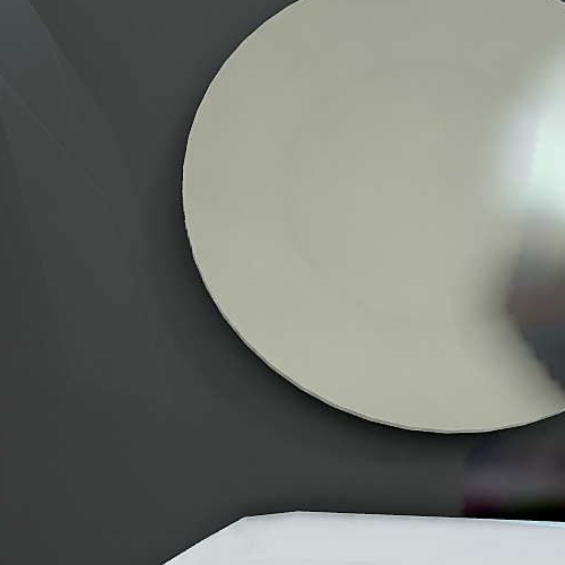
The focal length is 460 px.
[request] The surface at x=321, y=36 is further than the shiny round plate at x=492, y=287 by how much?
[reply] 34 millimeters.
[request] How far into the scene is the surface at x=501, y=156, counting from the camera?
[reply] 205 millimeters.
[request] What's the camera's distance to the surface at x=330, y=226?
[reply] 201 millimeters.
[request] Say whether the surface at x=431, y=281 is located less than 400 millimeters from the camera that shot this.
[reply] Yes.
